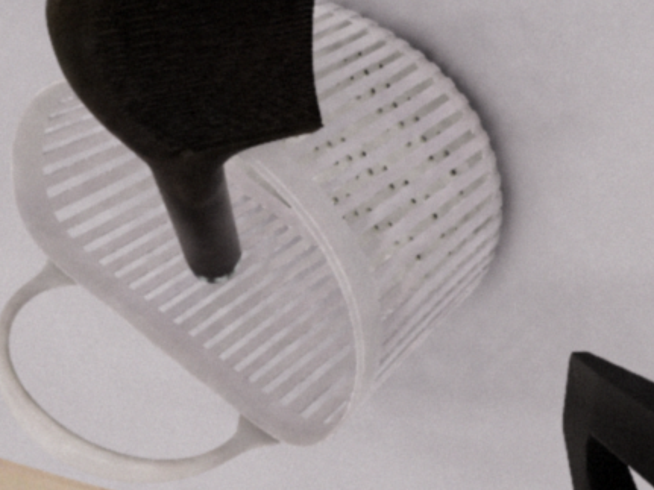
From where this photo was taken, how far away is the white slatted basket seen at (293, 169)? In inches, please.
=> 11.9
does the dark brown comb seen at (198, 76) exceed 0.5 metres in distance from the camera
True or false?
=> False.
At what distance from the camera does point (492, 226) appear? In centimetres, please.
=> 36.6
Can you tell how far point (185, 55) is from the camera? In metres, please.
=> 0.231
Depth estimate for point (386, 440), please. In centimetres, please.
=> 45.8
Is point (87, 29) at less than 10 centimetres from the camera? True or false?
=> False.
